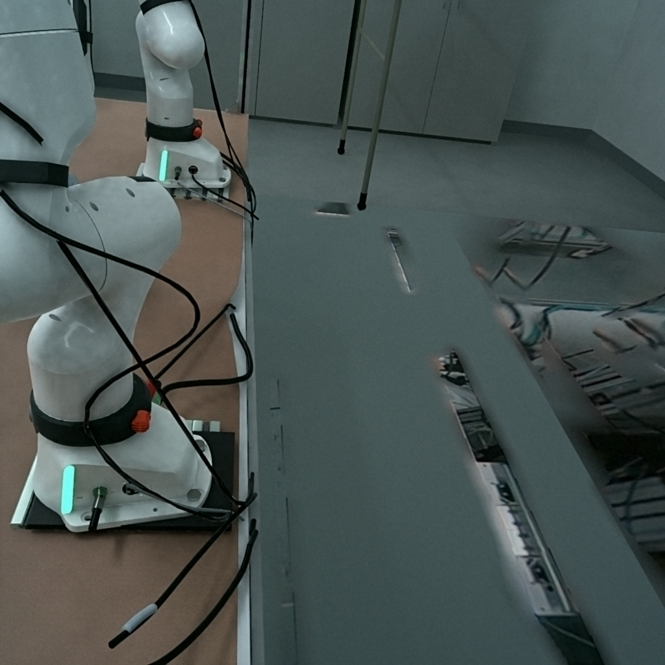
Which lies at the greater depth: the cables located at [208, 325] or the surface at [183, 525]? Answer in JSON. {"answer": "cables located at [208, 325]"}
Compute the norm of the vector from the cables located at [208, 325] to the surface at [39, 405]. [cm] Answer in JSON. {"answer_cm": 44.1}
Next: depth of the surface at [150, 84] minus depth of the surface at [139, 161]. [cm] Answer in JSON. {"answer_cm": -25.4}
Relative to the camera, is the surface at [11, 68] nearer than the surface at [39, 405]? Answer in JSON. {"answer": true}
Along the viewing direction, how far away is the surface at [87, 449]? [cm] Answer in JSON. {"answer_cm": 75.1}
